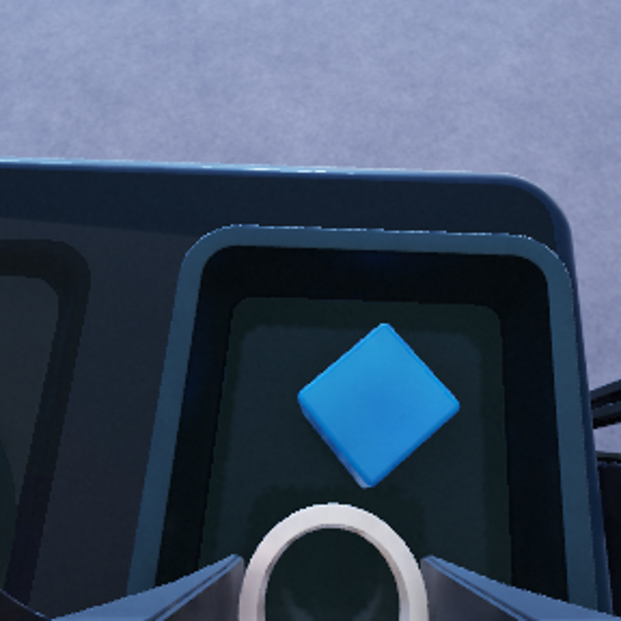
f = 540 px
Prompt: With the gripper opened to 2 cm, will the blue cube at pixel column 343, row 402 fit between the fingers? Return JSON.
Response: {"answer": false}

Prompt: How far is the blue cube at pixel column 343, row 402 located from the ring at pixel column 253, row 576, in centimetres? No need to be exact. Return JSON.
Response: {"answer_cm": 4}

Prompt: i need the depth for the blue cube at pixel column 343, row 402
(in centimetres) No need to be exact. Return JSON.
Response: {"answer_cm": 13}

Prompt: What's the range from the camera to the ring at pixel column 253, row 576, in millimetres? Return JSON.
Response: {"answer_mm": 117}

